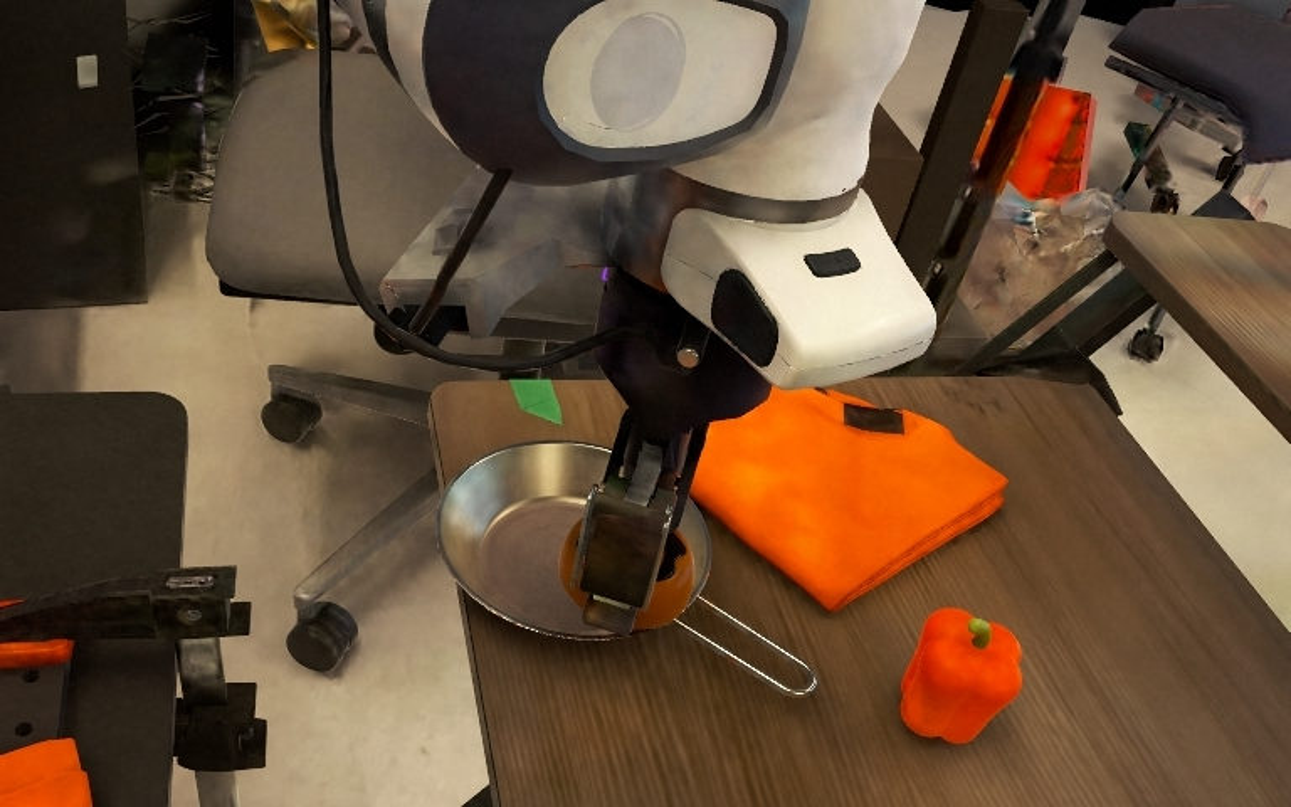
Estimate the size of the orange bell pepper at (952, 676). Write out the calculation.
Actual size ≈ 5.1 cm
Edge pixels: (911, 660), (1011, 700)
Size in the image = √((1011 − 911)² + (700 − 660)²) = 108 px
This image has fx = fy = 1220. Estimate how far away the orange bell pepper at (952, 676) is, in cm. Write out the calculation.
Depth = focal length × actual size / size in the image = 1220 × 5.1 / 108 = 57.6 cm
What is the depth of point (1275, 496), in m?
1.993
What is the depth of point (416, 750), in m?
1.300
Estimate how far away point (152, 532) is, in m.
0.575
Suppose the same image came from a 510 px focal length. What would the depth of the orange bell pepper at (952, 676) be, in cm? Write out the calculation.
Depth = focal length × actual size / size in the image = 510 × 5.1 / 108 = 24.1 cm
